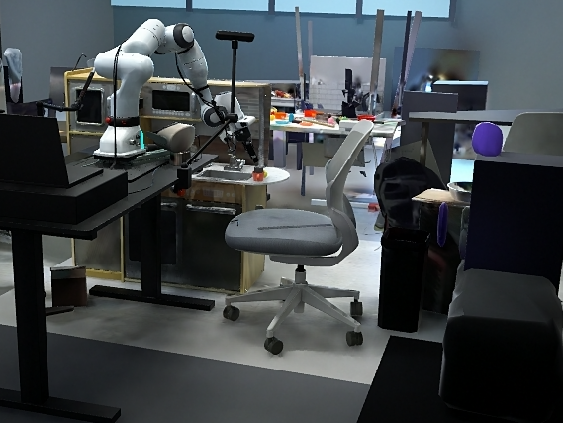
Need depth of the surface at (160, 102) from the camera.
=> 375 cm
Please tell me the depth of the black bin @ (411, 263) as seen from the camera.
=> 321 cm
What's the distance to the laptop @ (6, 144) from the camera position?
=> 231 cm
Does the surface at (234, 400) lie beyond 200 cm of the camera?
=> Yes
